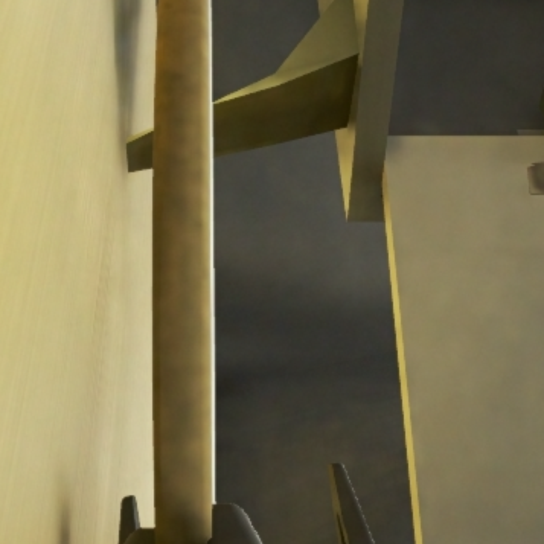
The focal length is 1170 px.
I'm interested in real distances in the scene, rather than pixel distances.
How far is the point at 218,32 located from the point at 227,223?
0.233m

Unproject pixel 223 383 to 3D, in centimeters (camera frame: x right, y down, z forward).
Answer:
(-5.7, 13.0, 136.7)

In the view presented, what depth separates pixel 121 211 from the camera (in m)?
0.581

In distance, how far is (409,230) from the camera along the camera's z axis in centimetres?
55.5

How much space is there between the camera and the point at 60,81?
1.158ft

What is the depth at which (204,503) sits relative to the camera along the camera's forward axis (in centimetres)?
9.9

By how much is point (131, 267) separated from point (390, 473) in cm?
58.3

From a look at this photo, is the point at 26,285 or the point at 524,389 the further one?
the point at 524,389

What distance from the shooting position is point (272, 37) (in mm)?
1120

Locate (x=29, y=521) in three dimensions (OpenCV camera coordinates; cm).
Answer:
(-6.1, 6.3, 29.2)

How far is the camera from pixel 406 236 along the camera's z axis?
553mm

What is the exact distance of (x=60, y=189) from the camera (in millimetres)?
352

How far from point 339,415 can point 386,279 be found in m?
0.172

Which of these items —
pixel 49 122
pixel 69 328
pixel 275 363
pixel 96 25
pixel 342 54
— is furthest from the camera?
pixel 275 363

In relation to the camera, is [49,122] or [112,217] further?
[112,217]

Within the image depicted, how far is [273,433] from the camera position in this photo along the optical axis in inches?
52.15

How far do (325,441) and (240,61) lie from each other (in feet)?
1.389
